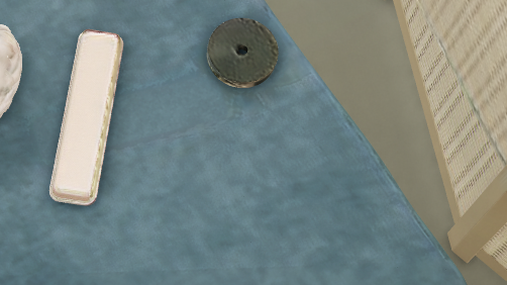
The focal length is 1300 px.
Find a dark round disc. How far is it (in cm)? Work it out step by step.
Position in the image: (250, 36)
Edges: (207, 53), (278, 53)
Size in pixels = 278 - 207 = 71 px
Physical size ≈ 8.2 cm
Depth = focal length · physical size / size in pixels = 1300 · 8.2 / 71 = 150.1 cm
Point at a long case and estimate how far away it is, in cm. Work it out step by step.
Position in the image: (100, 48)
Edges: (71, 200), (101, 31)
Size in pixels = √((101 - 71)² + (200 - 31)²) = 172 px
Physical size ≈ 19.9 cm
Depth = focal length · physical size / size in pixels = 1300 · 19.9 / 172 = 150.4 cm
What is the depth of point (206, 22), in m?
1.513
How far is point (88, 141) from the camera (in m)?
1.420
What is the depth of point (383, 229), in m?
1.438
